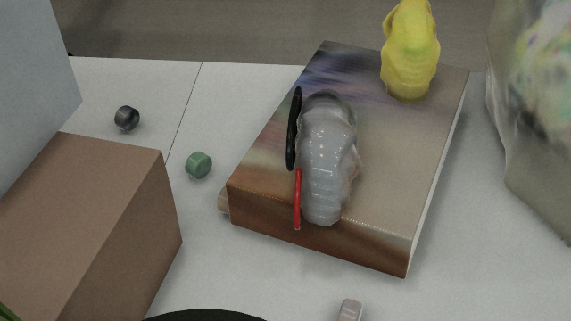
How far from the camera would you say point [446, 137] is? Use centimeters.

43.1 cm

What's the depth of point [177, 193] in this frame? Use centimeters.

45.7 cm

Please tell me the depth of the dark cylinder @ [127, 117] as seen from the camera. Use centimeters.

49.9 cm

What's the depth of point [508, 312] in this frame? Use centimeters.

37.3 cm

If I drew a straight line from point [501, 201] to the dark cylinder @ [127, 117], how long would it be? Use centimeters.

31.2 cm

What depth does the camera see point [525, 154] at? Use centimeters.

42.4 cm

the camera and point [102, 220] less than 50 cm apart? Write 1 for yes and 0 for no.

1

